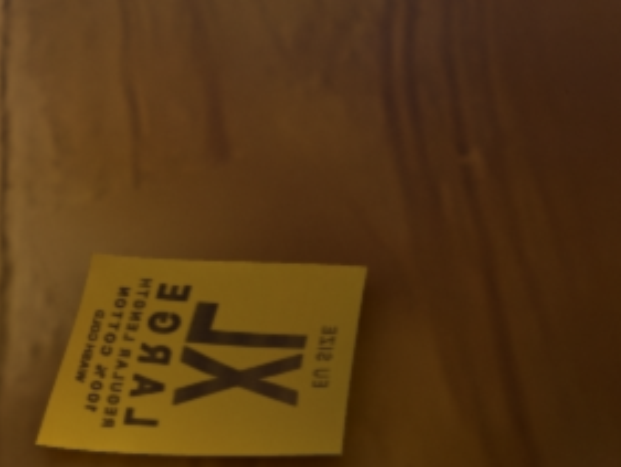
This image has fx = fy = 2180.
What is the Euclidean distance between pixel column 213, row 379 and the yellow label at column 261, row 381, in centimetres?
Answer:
about 0.6 cm
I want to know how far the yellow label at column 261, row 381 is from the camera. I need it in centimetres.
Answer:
about 27.9 cm
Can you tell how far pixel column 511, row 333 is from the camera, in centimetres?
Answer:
about 28.9 cm
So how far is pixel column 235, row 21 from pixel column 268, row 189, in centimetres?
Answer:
about 4.7 cm
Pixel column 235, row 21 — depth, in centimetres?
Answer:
about 35.3 cm
